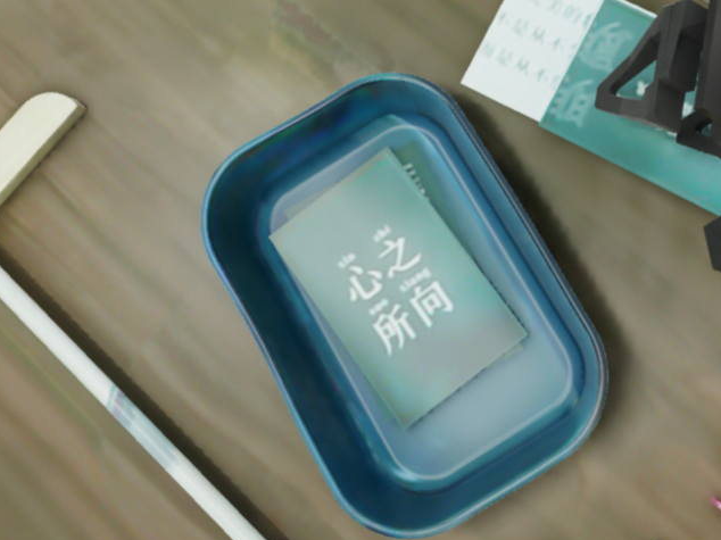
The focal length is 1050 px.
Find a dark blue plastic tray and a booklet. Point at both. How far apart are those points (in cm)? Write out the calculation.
Dark blue plastic tray: at (295, 340), depth ≈ 62.6 cm
Booklet: at (364, 226), depth ≈ 65.2 cm
Difference in the image plane ≈ 7.6 cm
Depth difference = 65.2 - 62.6 = 2.6 cm
Straight-line distance = √(difference in the image plane² + depth difference²) = √(7.6² + 2.6²) = 8.0 cm
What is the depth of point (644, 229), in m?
0.642
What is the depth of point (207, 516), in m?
0.641
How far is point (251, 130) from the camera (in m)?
0.680
